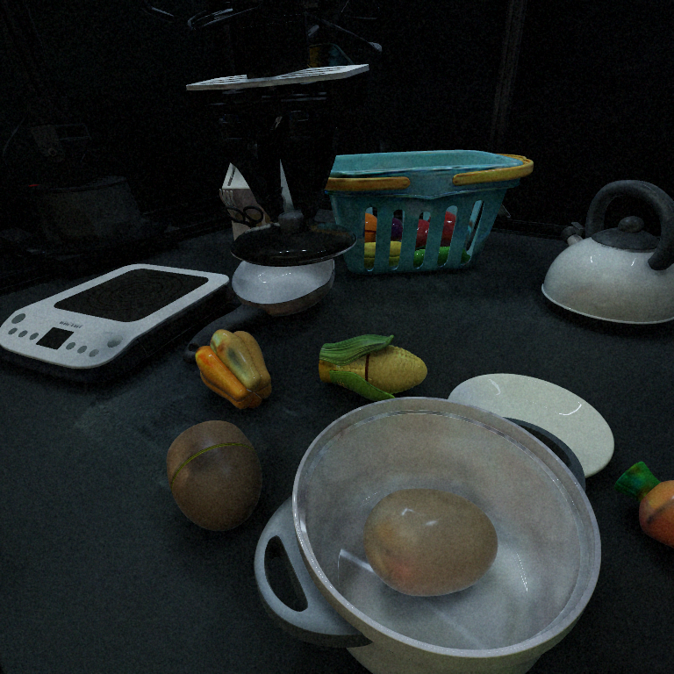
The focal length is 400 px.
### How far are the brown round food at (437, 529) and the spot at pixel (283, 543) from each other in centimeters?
6.2

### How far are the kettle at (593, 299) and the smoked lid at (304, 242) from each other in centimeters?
27.3

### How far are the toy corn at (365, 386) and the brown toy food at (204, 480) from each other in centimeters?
12.8

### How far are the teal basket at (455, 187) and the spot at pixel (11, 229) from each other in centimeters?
72.6

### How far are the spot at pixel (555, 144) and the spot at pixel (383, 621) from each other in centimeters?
66.6

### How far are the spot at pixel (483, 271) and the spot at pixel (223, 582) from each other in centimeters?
46.1

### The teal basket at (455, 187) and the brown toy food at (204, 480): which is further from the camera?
teal basket

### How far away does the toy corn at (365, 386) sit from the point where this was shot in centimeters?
28.4

